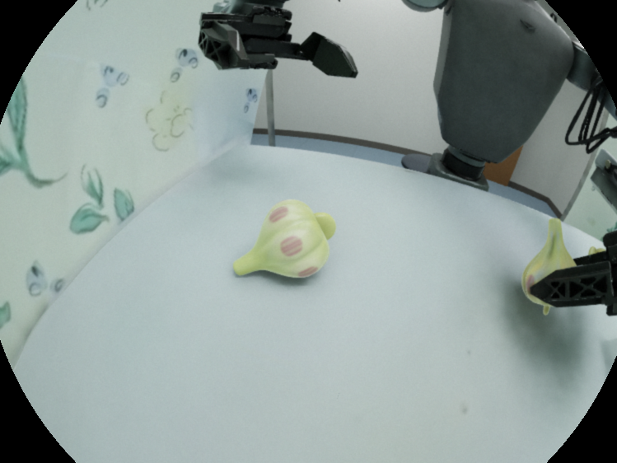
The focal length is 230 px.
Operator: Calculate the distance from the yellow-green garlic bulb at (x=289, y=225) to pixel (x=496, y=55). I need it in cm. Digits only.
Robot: 33.4
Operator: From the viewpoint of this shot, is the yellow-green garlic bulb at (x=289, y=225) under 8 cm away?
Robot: No
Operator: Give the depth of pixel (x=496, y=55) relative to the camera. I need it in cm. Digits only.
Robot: 15.3
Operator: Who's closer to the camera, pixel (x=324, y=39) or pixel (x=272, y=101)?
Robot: pixel (x=324, y=39)
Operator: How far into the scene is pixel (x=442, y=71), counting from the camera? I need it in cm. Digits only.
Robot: 24.0
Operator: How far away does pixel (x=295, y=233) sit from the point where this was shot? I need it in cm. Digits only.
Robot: 14.3
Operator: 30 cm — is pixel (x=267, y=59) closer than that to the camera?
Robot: Yes
